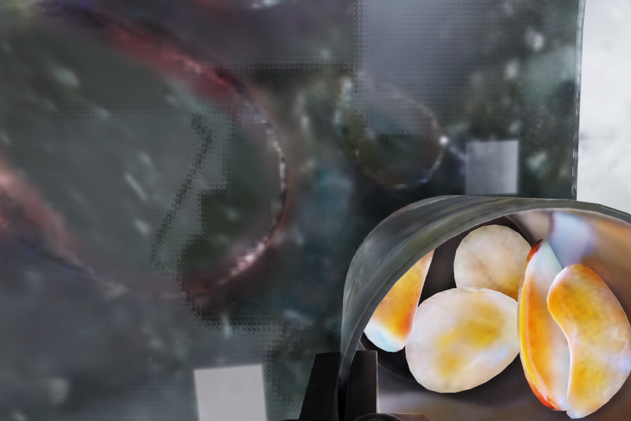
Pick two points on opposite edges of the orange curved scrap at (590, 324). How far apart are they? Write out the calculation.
True size ≈ 4.4 cm
Opposite edges: (579, 263), (605, 403)
Size in pixels = sqrt((605 - 579)^2 + (403 - 263)^2) = 142 px
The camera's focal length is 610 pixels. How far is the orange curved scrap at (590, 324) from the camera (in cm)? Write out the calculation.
Distance from the camera = focal length * true size / size in pixels = 610 * 4.4 / 142 = 18.9 cm
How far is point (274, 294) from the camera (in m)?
0.246
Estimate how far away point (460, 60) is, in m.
0.232
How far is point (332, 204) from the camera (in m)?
0.240
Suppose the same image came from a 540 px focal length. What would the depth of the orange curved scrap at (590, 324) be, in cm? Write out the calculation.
Distance from the camera = focal length * true size / size in pixels = 540 * 4.4 / 142 = 16.7 cm
